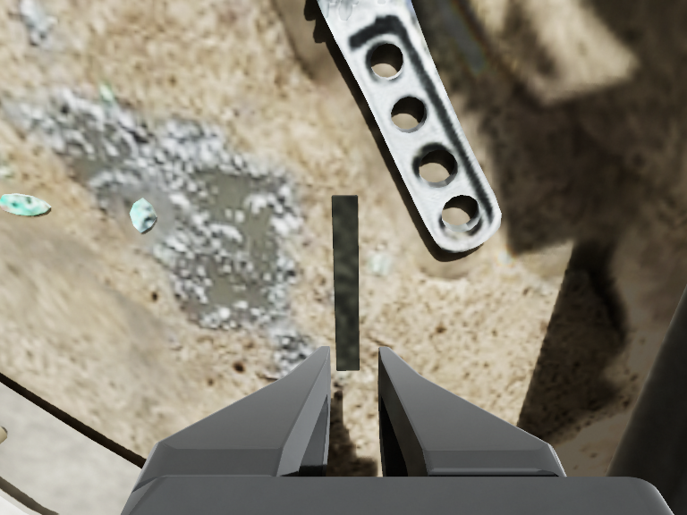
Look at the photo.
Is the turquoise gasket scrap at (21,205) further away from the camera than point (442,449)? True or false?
true

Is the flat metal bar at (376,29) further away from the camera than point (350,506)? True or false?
true

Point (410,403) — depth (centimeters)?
9.6 centimeters

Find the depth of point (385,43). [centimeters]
18.9 centimeters

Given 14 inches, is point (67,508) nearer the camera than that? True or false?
true

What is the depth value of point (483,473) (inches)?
2.8 inches

